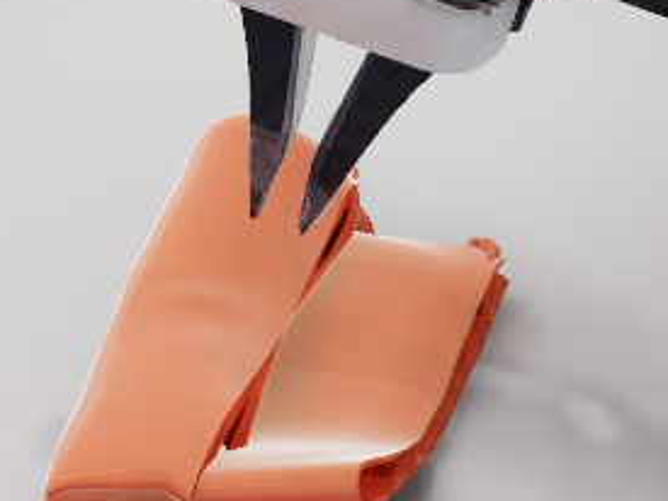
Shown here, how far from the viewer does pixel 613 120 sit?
1181 millimetres

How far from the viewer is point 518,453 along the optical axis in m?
1.036

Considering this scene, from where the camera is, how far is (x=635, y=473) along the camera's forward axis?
1.030 metres

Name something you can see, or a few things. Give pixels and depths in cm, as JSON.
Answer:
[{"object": "orange rag", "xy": [290, 331], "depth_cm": 105.9}]

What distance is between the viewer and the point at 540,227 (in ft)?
3.707

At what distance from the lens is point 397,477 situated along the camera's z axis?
1.002 metres

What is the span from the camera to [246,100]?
118.5 centimetres

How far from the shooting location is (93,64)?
1.202m
